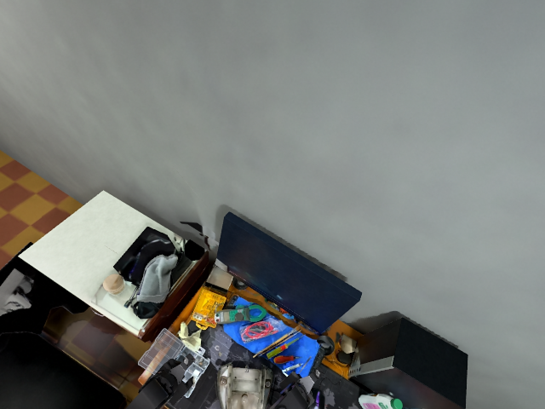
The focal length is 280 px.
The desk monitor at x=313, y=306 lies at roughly 100.4 centimeters from the camera.
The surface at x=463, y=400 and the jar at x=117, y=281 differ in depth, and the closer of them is the surface at x=463, y=400.
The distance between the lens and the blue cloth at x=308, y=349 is 109.9 centimeters.
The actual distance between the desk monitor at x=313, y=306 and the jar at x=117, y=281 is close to 76.7 centimeters.
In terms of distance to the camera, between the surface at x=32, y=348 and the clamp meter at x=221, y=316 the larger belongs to the surface at x=32, y=348.
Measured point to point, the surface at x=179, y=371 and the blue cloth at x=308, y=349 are 51.4 centimeters apart.
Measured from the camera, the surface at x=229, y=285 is 122.7 centimeters away.
